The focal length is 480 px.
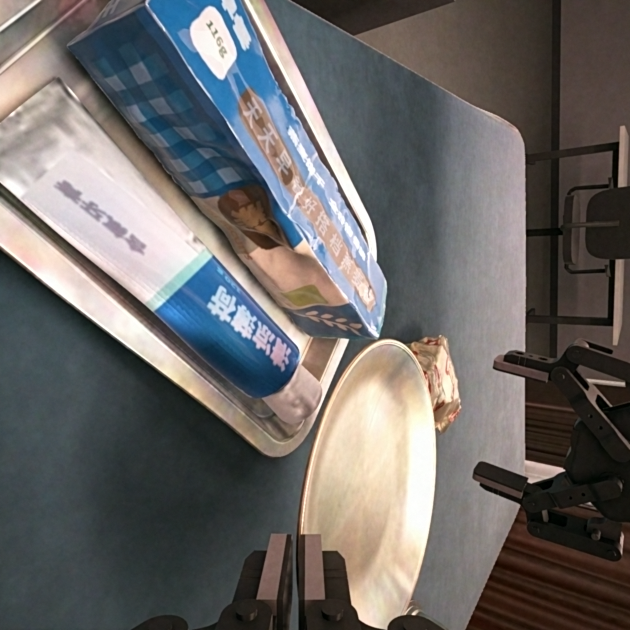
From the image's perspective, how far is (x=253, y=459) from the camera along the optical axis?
0.917 feet

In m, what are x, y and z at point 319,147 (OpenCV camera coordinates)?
(0.003, -0.103, 0.295)

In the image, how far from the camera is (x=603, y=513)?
1.067ft

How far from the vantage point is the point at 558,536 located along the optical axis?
34.3 centimetres

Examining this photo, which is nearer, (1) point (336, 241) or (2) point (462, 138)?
(1) point (336, 241)

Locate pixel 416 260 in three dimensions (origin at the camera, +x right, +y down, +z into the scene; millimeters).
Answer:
(98, -53, 464)

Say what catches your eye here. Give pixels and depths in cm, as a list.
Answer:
- blue box (135, 49): 16.5 cm

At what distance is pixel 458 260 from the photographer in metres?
0.57

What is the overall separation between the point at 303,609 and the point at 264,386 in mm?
125

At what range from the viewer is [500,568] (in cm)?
81.9

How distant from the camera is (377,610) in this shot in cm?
21.8

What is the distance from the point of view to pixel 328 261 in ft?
0.81

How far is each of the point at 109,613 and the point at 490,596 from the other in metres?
0.76

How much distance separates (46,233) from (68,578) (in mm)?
135

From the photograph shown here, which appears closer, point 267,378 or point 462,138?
point 267,378

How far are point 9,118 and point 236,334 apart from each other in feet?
0.38

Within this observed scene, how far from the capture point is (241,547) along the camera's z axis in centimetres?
27.4

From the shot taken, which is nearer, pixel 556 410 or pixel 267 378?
pixel 267 378
